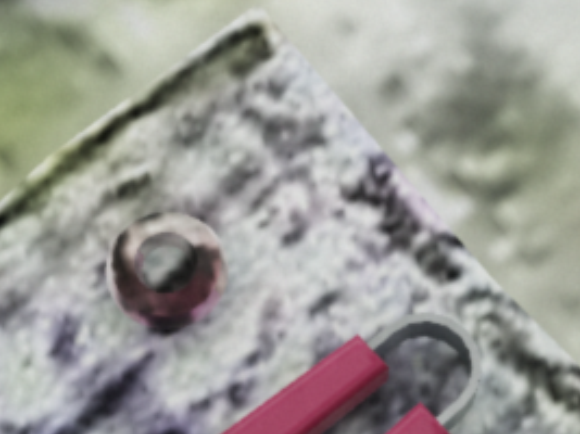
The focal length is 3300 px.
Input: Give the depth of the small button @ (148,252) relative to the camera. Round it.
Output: 36 centimetres.
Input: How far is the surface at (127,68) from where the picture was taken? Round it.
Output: 38 centimetres.
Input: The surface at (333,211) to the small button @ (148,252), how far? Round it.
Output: 2 centimetres.
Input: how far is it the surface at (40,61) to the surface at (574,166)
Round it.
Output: 6 centimetres.
